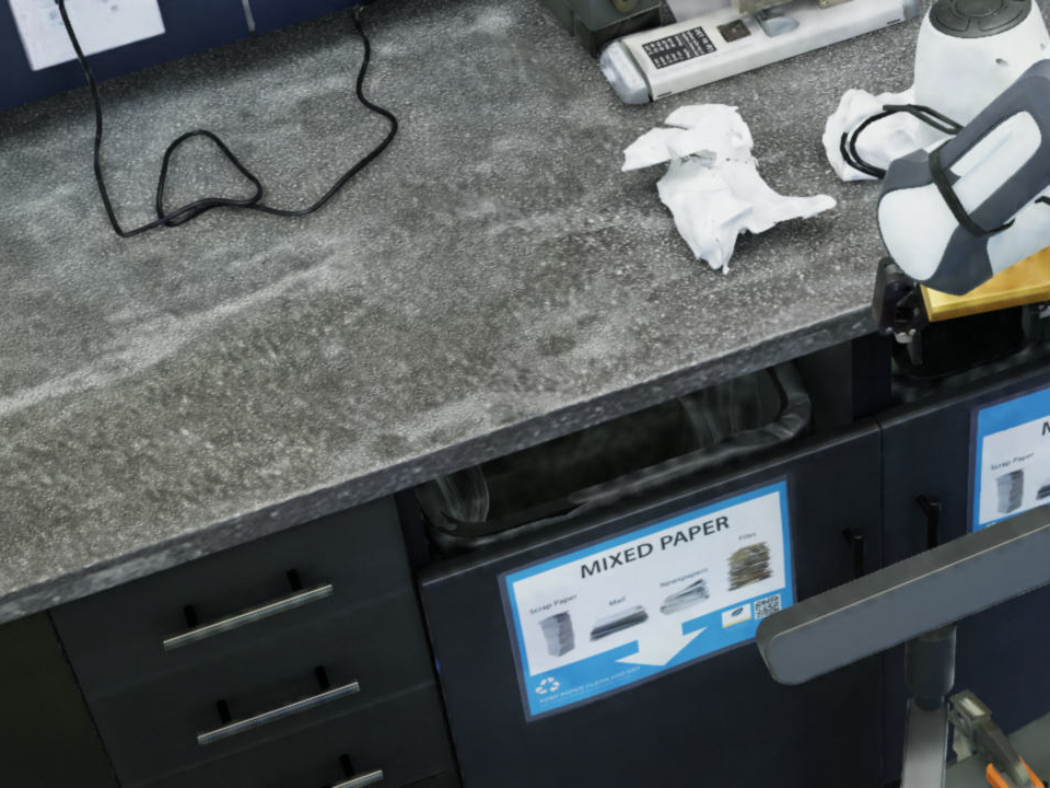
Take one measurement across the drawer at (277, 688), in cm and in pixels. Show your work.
Real span ≈ 30.6 cm
Opposite edges: (105, 747), (425, 638)
Span in the image = √((425 - 105)² + (747 - 638)²) = 338 px
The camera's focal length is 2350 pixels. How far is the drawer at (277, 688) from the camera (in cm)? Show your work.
Depth = focal length × real span / span in the image = 2350 × 30.6 / 338 = 212.8 cm
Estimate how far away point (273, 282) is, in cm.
215.1
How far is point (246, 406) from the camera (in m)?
2.045
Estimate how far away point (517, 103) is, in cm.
229.3
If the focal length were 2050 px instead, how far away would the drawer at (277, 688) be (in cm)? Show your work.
Depth = focal length × real span / span in the image = 2050 × 30.6 / 338 = 185.6 cm
